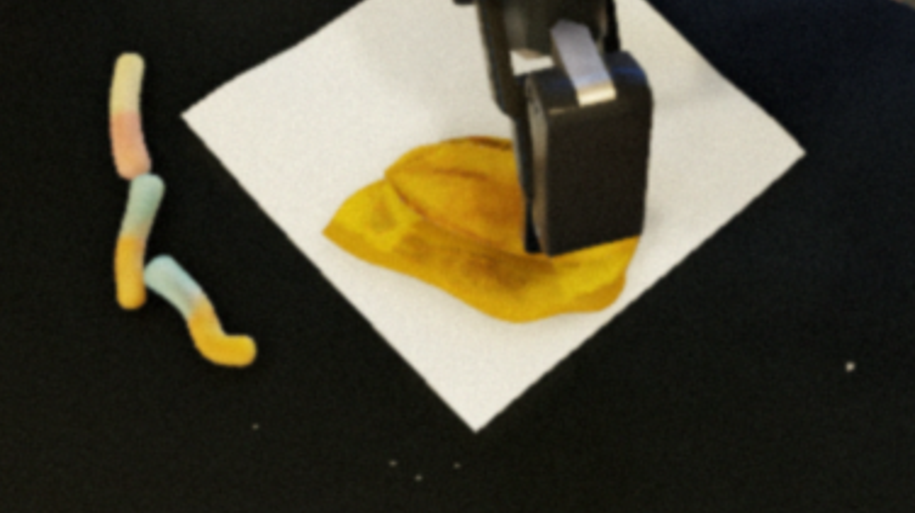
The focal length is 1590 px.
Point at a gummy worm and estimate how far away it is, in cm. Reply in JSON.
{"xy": [195, 309], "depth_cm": 54.7}
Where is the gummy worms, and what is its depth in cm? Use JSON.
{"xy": [127, 122], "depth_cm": 57.7}
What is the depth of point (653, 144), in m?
0.603
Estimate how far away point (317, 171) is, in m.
0.584
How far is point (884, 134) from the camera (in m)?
0.621
